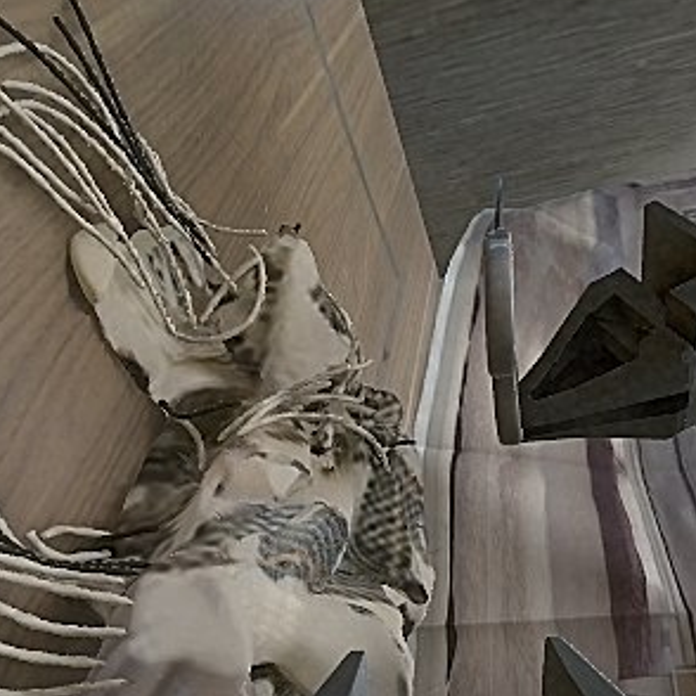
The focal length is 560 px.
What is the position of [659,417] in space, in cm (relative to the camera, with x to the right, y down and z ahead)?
(14.0, 3.3, 22.8)

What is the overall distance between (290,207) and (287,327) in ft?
0.723

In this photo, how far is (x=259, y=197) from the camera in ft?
1.510

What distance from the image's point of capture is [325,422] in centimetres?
26.5

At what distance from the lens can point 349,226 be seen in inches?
24.69

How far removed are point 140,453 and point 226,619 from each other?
0.135 meters

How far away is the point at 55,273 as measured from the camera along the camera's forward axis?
278 mm

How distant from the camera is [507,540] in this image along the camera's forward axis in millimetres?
559

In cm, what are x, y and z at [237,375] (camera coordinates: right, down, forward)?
(-5.0, 2.0, 29.7)

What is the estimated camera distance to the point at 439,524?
2.003 ft

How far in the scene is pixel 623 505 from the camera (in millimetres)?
570

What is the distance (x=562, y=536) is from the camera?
53.4 centimetres

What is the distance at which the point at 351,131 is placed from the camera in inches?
27.00

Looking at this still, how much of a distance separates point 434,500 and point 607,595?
227 mm

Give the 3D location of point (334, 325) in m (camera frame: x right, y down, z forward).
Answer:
(-0.002, -0.006, 0.318)
